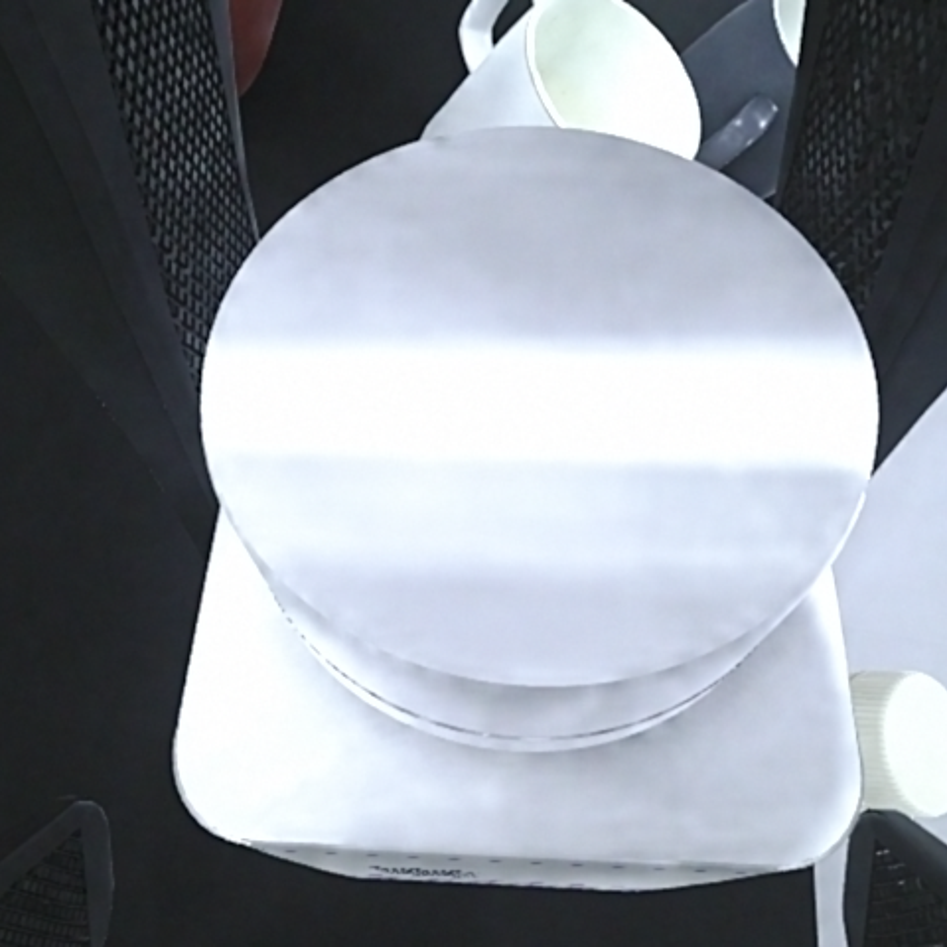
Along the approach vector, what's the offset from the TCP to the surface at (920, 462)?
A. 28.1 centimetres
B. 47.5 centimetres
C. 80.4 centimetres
A. 28.1 centimetres
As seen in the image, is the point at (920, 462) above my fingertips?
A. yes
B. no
A. yes
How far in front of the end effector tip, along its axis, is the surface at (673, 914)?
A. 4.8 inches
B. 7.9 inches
B. 7.9 inches
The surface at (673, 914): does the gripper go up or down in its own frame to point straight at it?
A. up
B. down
B. down
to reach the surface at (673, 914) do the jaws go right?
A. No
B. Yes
B. Yes
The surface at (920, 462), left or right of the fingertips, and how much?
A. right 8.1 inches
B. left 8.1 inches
A. right 8.1 inches
